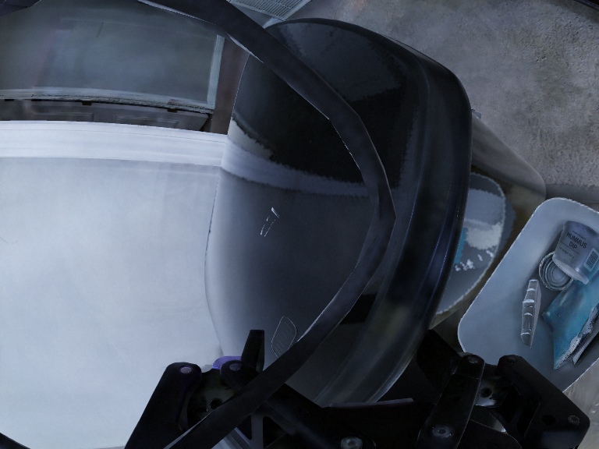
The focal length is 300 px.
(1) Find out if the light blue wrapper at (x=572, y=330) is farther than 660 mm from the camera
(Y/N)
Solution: N
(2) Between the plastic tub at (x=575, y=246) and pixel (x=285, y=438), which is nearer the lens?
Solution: pixel (x=285, y=438)
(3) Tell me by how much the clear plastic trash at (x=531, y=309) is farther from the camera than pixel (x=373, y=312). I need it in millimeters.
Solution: That's about 291 mm.
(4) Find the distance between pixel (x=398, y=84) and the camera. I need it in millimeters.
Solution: Approximately 122 mm.
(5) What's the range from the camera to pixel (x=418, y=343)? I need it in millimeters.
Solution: Depth: 134 mm.
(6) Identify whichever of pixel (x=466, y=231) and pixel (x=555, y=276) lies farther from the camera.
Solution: It would be pixel (x=555, y=276).
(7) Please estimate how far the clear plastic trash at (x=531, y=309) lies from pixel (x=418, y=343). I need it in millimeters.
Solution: 492 mm
